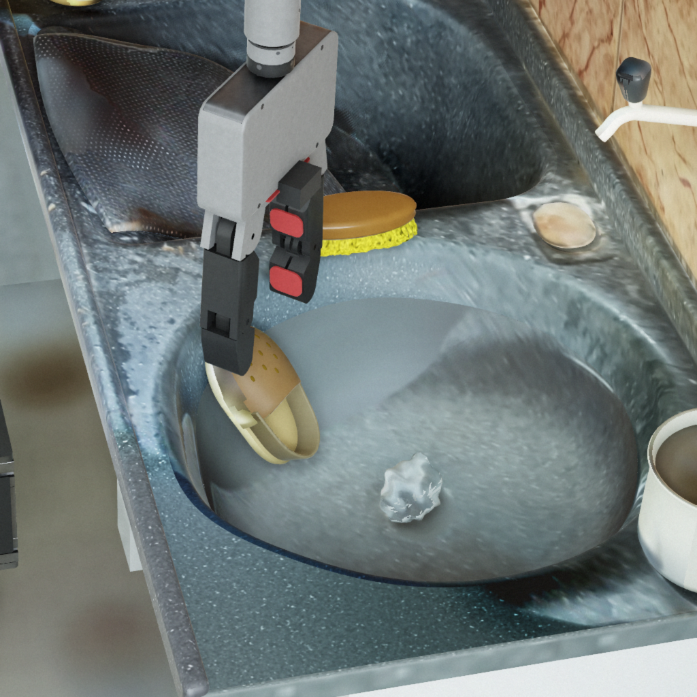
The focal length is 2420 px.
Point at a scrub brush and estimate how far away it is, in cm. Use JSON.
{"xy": [374, 224], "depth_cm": 239.4}
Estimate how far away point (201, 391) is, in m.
2.313
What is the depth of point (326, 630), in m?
2.016
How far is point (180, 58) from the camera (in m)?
2.746
